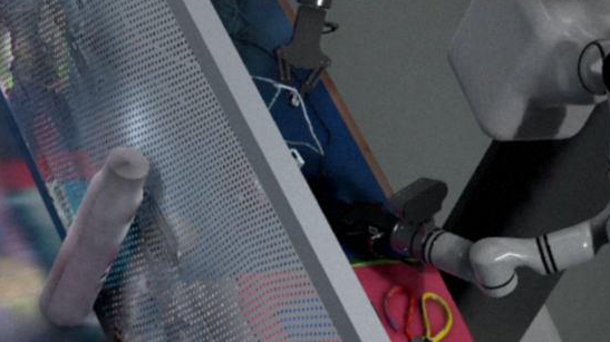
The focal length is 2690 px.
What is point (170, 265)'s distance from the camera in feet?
12.452

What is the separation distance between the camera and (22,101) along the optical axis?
416.9cm

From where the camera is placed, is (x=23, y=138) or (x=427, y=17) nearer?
(x=23, y=138)

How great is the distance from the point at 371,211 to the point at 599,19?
1.559ft

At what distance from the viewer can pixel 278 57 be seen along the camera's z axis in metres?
4.216

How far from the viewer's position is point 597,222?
4.024 meters

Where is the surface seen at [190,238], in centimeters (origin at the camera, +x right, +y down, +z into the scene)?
(-15.9, 9.4, 373.5)

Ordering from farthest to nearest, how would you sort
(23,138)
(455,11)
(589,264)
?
1. (455,11)
2. (589,264)
3. (23,138)

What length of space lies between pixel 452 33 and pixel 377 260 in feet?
5.502

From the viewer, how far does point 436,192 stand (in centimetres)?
407.8

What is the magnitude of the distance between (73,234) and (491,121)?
0.705 meters

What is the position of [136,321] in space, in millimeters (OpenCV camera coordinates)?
(-244, 218, 3906)

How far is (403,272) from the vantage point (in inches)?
167.77

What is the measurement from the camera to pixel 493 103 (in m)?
4.125

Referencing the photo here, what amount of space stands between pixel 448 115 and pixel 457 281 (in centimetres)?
114.6

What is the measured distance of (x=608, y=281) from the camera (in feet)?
18.104

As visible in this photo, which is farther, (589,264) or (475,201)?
(589,264)
